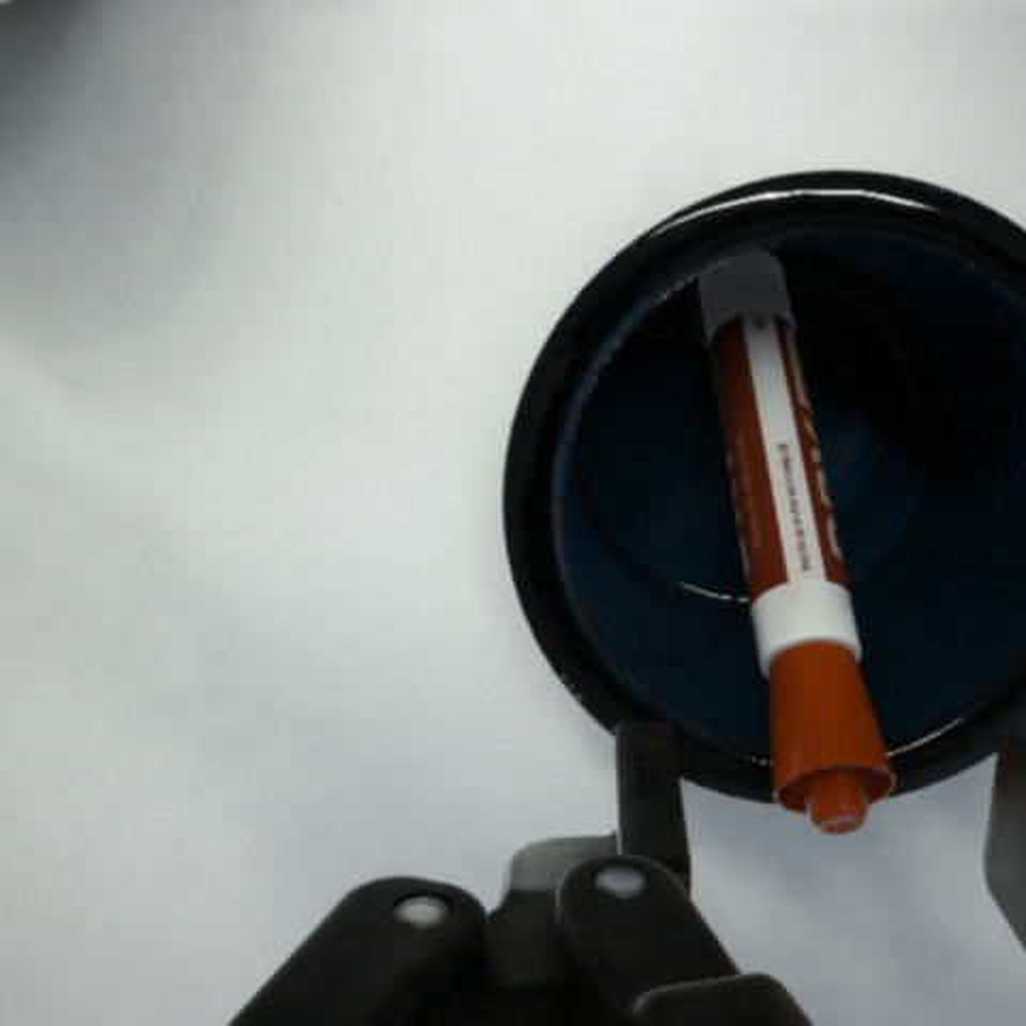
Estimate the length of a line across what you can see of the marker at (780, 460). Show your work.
Physical span ~ 1.7 cm
Opposite edges: (729, 469), (820, 453)
Span in pixels = sqrt((820 - 729)**2 + (469 - 453)**2) = 92 px
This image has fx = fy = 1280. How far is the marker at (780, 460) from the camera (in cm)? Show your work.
Distance from the camera = focal length * physical span / span in pixels = 1280 * 1.7 / 92 = 23.7 cm
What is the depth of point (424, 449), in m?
0.29
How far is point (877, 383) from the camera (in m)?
0.28
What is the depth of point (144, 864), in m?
0.32
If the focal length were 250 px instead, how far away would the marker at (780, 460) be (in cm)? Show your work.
Distance from the camera = focal length * physical span / span in pixels = 250 * 1.7 / 92 = 4.6 cm
